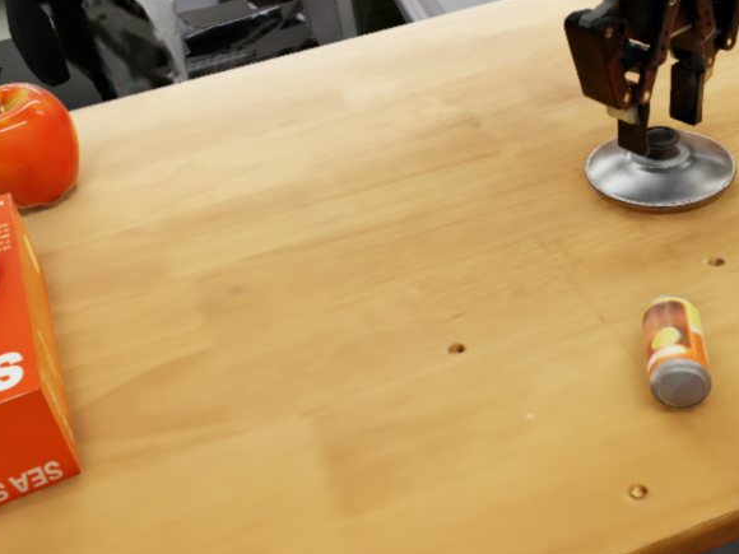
Q: How far does the camera sit from the red apple near [13, 135]? Report lengths in centimeters.
A: Roughly 65.9 centimetres.
Q: I need to know: is the small yellow orange can near [674, 372] nearer the camera than the spot at [270, 242] is? (yes/no)
A: yes
Q: From the camera, how far is the spot at [728, 490]? Report lengths in centimeters.
A: Somewhere near 41.8 centimetres.
